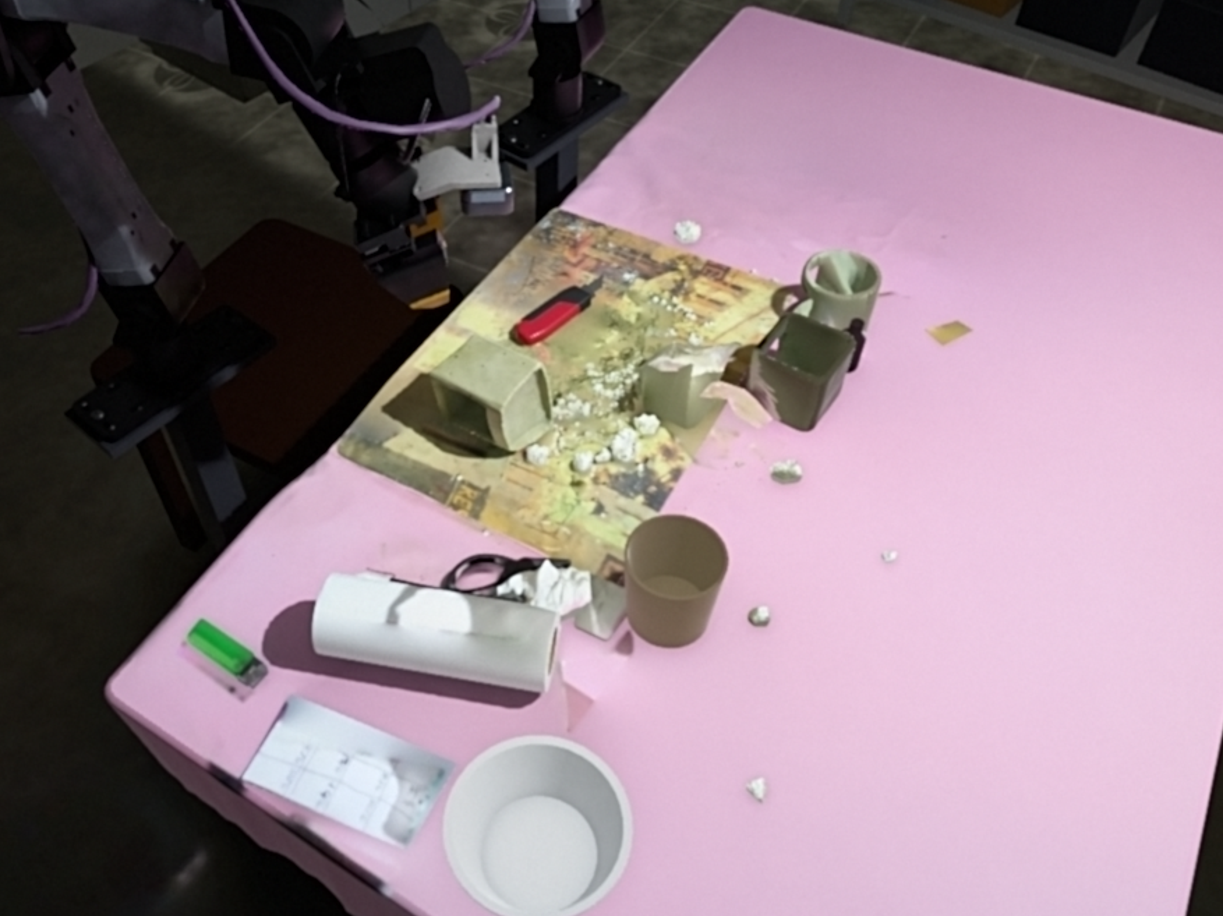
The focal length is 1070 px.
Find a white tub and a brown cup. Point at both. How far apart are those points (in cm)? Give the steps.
White tub: at (544, 835), depth ≈ 79.8 cm
Brown cup: at (660, 579), depth ≈ 94.1 cm
Gap across the image ≈ 20.3 cm
Depth gap = 94.1 - 79.8 = 14.3 cm
Total distance = √(gap across the image² + depth gap²) = √(20.3² + 14.3²) = 24.8 cm
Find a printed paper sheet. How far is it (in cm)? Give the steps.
Location: (303, 760)
Opposite edges: (265, 735), (432, 806)
Apparent span = √((432 - 265)² + (806 - 735)²) = 181 px
True span ≈ 14.9 cm
Distance from the camera = focal length × true span / apparent span = 1070 × 14.9 / 181 = 88.1 cm
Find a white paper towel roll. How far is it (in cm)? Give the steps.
Location: (424, 636)
Opposite edges: (315, 610), (556, 651)
Apparent span = √((556 - 315)² + (651 - 610)²) = 244 px
True span ≈ 19.6 cm
Distance from the camera = focal length × true span / apparent span = 1070 × 19.6 / 244 = 86.0 cm
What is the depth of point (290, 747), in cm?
84.9
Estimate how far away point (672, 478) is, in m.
1.019
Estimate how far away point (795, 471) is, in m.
1.003
